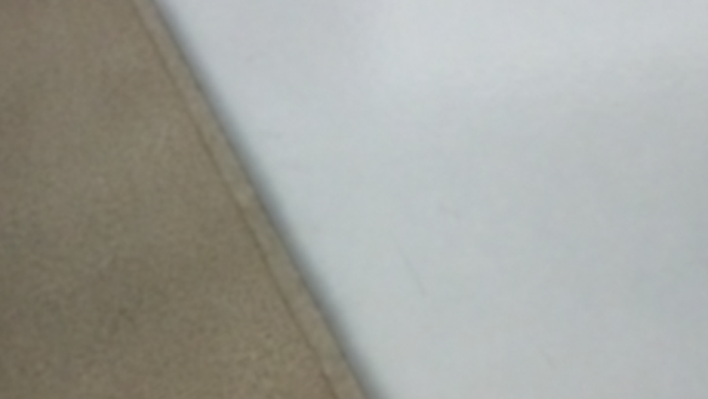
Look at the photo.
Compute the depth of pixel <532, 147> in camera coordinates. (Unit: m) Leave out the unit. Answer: 0.280
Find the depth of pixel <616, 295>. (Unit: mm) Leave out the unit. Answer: 258
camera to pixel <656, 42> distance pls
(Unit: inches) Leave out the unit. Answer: 11.8
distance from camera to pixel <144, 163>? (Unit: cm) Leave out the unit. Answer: 26.5
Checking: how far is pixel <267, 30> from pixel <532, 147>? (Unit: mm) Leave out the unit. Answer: 132
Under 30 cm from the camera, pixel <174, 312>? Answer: yes
